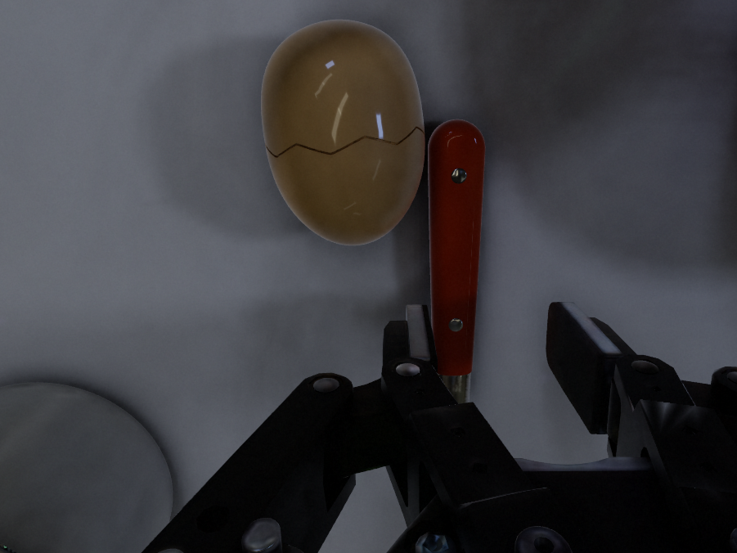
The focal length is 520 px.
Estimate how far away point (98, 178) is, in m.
0.171
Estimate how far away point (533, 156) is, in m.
0.172
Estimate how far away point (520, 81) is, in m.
0.166
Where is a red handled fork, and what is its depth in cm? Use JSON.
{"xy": [454, 172], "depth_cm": 15.9}
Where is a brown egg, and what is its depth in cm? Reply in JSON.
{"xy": [330, 95], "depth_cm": 12.3}
